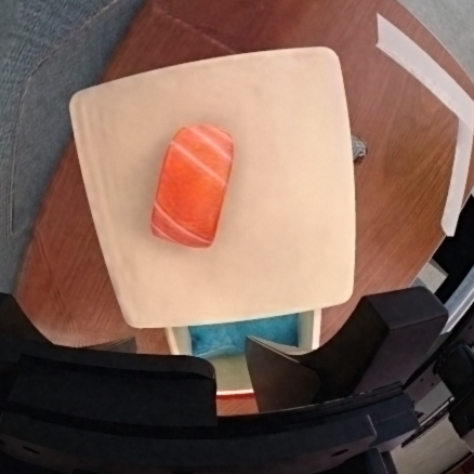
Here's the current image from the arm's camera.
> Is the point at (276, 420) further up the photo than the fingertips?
no
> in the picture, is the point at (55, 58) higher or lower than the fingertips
higher
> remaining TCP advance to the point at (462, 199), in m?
0.098
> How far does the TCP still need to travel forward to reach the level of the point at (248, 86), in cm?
3.7
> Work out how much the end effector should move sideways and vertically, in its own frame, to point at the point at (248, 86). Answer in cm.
3.0 to the right, then 13.0 up
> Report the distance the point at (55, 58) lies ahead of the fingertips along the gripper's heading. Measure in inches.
3.9
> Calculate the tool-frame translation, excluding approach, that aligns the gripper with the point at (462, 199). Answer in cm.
30.0 to the right, then 4.3 up
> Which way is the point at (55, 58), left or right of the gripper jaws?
left
